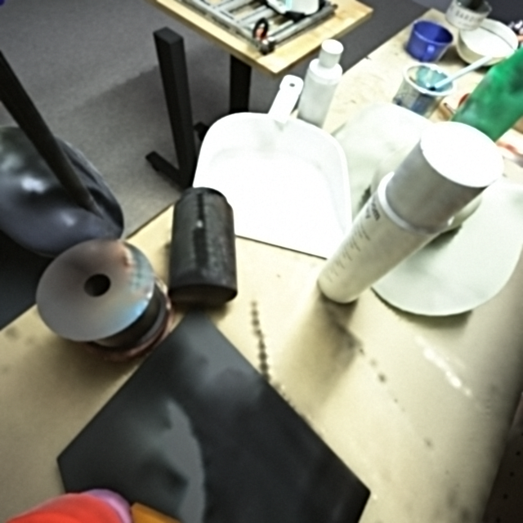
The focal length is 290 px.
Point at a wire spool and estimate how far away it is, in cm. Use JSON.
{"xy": [105, 314], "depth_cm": 26.5}
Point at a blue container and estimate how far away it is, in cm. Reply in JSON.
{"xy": [421, 40], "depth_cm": 70.5}
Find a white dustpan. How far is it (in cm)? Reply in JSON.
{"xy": [273, 202], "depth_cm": 48.2}
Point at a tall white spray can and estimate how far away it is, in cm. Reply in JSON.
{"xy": [373, 230], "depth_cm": 26.5}
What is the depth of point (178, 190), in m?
1.62
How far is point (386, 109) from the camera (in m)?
0.53
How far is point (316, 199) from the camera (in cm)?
49.5
